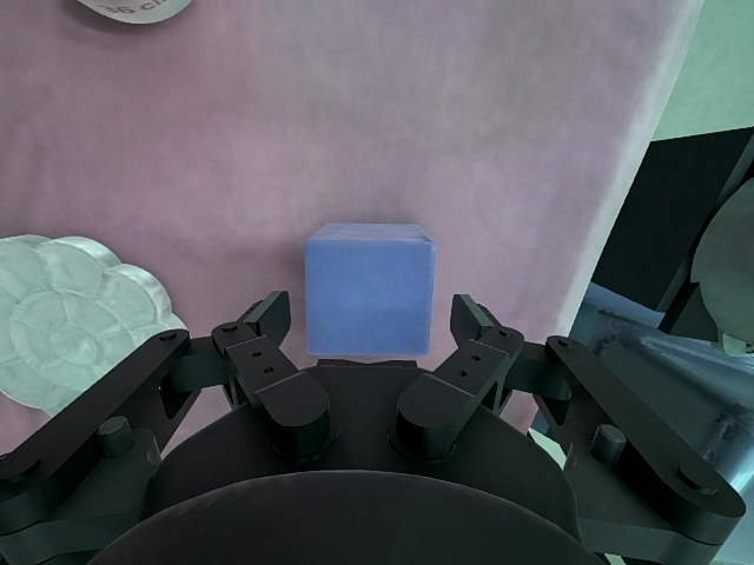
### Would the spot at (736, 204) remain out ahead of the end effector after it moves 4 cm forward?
Yes

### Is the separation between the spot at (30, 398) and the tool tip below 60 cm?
Yes

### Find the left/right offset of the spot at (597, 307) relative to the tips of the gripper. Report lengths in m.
Right by 0.329 m

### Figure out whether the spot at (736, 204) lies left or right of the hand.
Right

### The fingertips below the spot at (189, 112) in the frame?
Yes

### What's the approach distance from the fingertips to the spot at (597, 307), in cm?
23.7 cm

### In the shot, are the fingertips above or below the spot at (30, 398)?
Above

